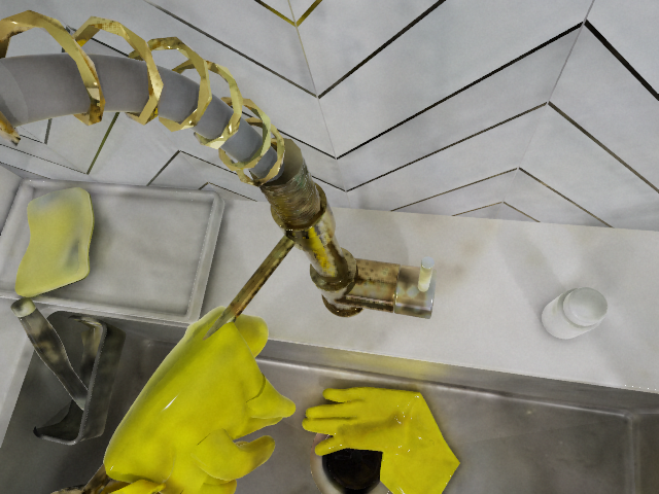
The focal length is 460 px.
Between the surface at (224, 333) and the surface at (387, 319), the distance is 225 millimeters.
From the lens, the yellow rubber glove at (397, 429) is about 627 millimeters away.
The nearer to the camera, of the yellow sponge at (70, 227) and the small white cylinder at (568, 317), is the small white cylinder.
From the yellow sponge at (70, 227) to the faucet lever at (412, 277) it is 381 millimeters.
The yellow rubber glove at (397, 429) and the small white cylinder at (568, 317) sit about 338 millimeters from each other.
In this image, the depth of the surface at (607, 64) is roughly 249 millimeters.
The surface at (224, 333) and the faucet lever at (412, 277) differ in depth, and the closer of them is the surface at (224, 333).
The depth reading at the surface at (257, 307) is 475 millimeters.
